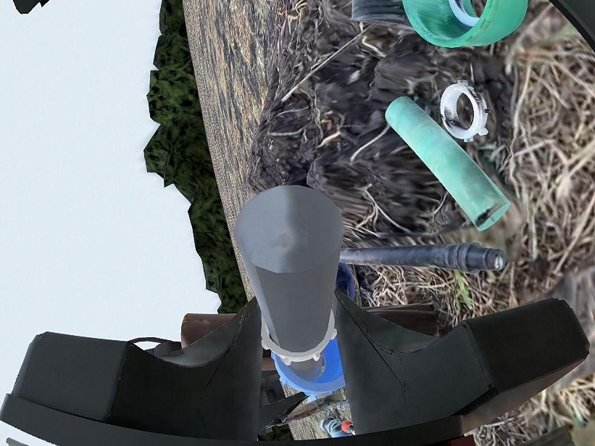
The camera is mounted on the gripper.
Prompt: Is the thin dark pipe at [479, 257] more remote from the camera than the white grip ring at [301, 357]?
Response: yes

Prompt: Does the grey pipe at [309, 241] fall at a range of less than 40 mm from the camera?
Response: no

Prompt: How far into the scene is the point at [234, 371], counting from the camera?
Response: That's 83 mm.

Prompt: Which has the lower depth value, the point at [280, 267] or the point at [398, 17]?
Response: It looks like the point at [280, 267] is nearer.

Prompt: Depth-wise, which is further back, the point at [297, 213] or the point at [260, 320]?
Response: My answer is the point at [260, 320].

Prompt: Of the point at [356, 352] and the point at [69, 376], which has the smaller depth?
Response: Closer: the point at [69, 376]

